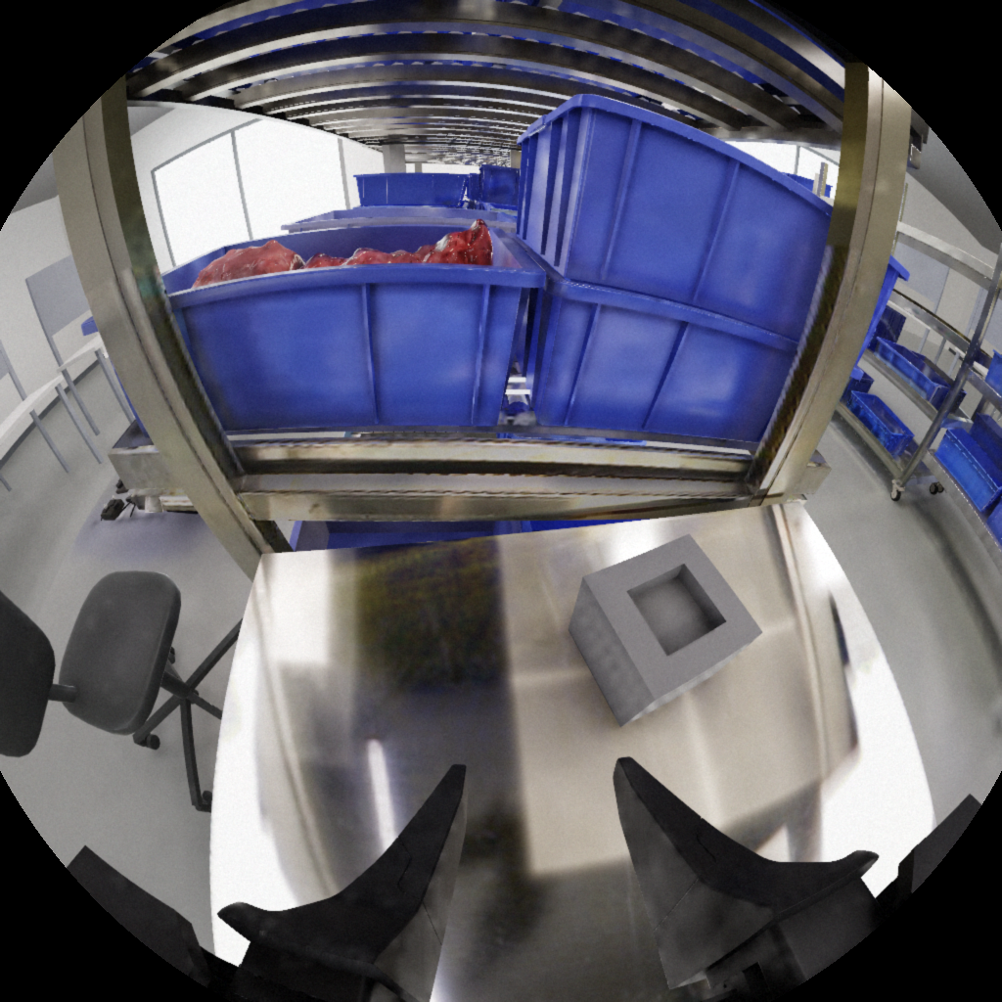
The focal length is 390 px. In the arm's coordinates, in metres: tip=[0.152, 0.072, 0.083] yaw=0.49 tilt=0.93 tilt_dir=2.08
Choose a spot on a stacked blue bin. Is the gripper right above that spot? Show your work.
Stacked blue bin: pixel (676, 238)
Where the gripper would land: (525, 789)
Gap right in the image ≈ 0.148 m
Gap up in the image ≈ 0.354 m
Image right, in the arm's axes = (cos(yaw), sin(yaw)) = (cos(0.49), sin(0.49)) = (0.882, 0.471)
Image up, in the arm's axes = (-sin(yaw), cos(yaw)) = (-0.471, 0.882)
Move = gap right × image right + gap up × image up = 0.148 × (0.882, 0.471) + 0.354 × (-0.471, 0.882) = (-0.036, 0.382) m
Target = tip + move = (0.152, 0.072) + (-0.036, 0.382) = (0.116, 0.454) m
Distance to move = √((-0.036)² + 0.382²) = 0.384 m
Lined up (within 0.02 m)? 0.384 ≥ 0.02, so no
